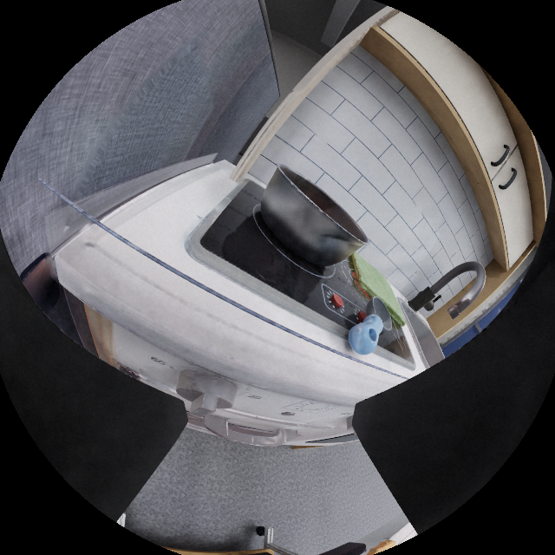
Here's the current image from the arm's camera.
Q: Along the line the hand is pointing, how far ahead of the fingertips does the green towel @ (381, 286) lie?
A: approx. 8.0 inches
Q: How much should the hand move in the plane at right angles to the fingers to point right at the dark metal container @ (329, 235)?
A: right 1.7 inches / up 3.4 inches
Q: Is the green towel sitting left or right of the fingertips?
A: right
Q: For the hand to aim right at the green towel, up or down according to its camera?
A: up
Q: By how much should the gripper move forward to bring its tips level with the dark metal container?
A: approx. 3.2 inches
